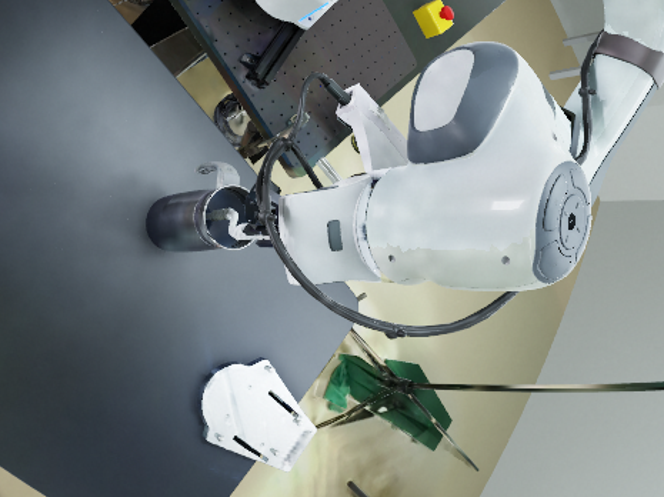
Q: Does the metal mounting plate at pixel (269, 429) lie farther from the camera than point (567, 159)?
A: yes
Q: Work out how far point (280, 406) is from the camera's viewpoint. Measure in cm. Leave out the unit.
A: 88.6
Q: How much distance separates the camera from point (270, 216) in cm? Leave out the unit.
A: 29.6
Q: Estimate how far the metal mounting plate at pixel (269, 429) lies from point (270, 216) in the physical scene. Measure in cm. Leave out the unit.
A: 68.8
